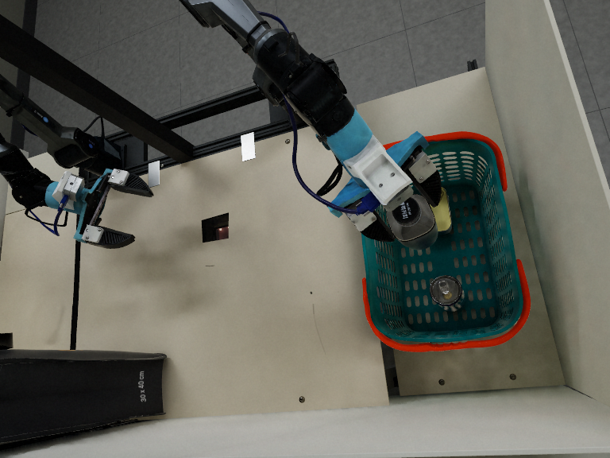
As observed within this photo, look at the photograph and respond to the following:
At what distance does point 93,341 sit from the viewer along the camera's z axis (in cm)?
108.7

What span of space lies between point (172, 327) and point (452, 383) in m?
0.624

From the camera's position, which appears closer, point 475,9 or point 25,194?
point 25,194

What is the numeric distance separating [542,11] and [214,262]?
77.6 cm

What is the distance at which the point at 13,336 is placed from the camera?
3.917ft

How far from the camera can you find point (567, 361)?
76.1cm

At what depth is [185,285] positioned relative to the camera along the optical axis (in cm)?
102.4

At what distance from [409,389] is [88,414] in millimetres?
625

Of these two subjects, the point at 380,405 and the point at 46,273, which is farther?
the point at 46,273

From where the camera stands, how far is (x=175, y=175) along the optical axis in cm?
111.4

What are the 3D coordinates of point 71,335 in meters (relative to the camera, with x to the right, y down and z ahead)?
(-0.595, 0.270, 1.118)

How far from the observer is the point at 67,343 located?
3.668 feet

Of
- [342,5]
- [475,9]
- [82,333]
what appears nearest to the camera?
[82,333]

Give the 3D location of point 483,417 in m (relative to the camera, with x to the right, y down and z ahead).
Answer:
(0.231, 0.245, 0.568)

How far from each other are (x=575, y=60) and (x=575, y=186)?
4.867 ft

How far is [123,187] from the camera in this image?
93.1cm

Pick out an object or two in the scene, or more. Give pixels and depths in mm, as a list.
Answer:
- teal basket (502, 316): 849 mm
- dark bottle (426, 231): 655 mm

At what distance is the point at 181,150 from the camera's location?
3.504 feet
